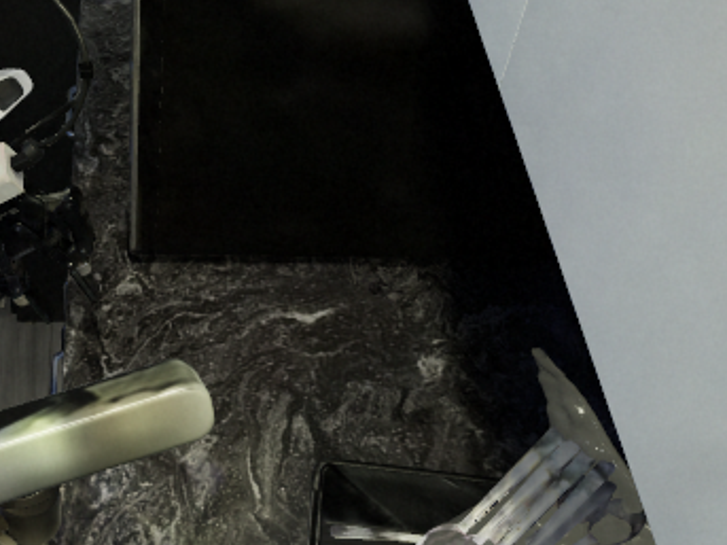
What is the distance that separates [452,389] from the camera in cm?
115.4

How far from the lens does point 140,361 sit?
1118 millimetres

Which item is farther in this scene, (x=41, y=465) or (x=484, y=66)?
(x=484, y=66)

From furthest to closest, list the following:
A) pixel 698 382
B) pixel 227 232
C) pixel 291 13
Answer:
1. pixel 227 232
2. pixel 291 13
3. pixel 698 382

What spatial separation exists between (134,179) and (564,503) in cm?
50.3

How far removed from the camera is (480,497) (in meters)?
0.993

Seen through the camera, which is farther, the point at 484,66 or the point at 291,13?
the point at 484,66

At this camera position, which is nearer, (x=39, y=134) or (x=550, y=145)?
(x=550, y=145)

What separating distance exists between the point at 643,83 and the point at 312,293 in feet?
2.351

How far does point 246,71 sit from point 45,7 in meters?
0.787

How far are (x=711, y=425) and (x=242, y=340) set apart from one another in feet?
2.436

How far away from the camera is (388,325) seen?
1202mm

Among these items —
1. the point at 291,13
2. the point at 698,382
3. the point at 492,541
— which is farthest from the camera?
the point at 291,13

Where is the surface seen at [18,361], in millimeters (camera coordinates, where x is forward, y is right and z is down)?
(2133, -638, 164)

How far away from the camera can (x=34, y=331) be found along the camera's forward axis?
2.189 meters

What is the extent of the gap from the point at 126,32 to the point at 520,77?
36.16 inches

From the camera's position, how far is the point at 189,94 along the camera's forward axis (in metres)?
1.060

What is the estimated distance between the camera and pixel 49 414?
507 mm

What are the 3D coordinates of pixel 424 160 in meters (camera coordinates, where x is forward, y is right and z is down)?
(1.154, 0.060, -0.110)

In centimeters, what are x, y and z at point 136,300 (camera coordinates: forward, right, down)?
(117.3, -22.9, 2.8)

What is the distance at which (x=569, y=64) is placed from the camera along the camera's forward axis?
61.6 centimetres

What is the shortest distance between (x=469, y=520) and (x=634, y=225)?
47.1 centimetres

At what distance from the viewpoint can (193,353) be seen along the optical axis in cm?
113.6
